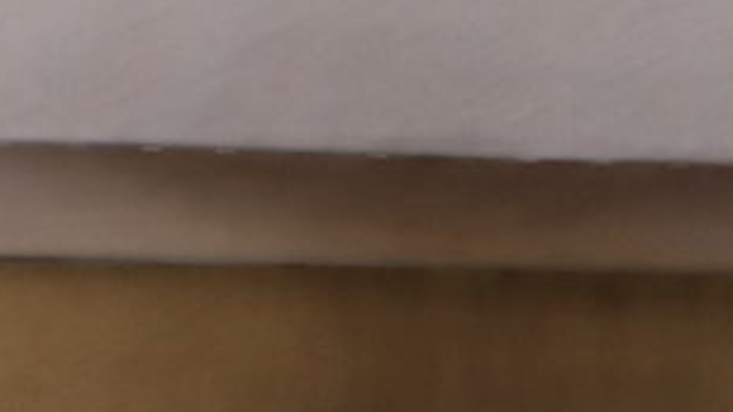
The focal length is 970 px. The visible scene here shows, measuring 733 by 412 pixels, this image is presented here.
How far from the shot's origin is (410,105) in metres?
0.07

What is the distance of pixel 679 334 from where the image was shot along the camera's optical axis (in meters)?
0.16

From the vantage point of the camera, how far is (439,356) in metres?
0.16

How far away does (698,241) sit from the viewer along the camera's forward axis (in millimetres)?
119

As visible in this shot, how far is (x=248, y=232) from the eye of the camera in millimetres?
125

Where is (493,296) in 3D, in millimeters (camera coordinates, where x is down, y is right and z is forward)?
(15, 22, 164)

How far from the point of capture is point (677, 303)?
16.1 cm

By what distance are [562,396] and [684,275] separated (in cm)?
2.9

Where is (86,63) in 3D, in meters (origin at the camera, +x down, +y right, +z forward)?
(-0.011, -0.021, 0.076)

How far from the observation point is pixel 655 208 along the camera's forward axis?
0.09 metres

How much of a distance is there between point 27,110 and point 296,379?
0.319ft

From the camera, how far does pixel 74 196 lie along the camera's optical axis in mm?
101

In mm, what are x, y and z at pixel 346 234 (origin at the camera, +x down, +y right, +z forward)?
(4, -2, 124)

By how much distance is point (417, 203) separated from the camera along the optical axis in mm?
97
